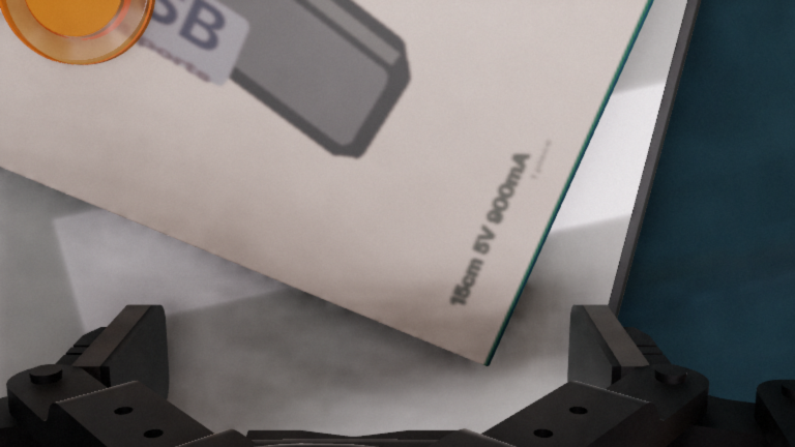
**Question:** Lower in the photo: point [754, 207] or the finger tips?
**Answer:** the finger tips

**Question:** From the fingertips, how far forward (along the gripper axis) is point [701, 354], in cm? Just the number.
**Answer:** 1.9

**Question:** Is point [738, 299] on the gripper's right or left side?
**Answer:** right

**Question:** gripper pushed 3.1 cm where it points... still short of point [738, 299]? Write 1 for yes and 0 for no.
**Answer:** 0

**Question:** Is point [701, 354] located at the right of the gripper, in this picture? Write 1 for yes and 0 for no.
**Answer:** 1

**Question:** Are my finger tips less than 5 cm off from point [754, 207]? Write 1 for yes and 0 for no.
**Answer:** 0

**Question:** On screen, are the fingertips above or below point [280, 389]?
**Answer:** above

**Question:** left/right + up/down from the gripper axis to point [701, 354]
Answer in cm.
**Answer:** right 8.0 and down 1.1

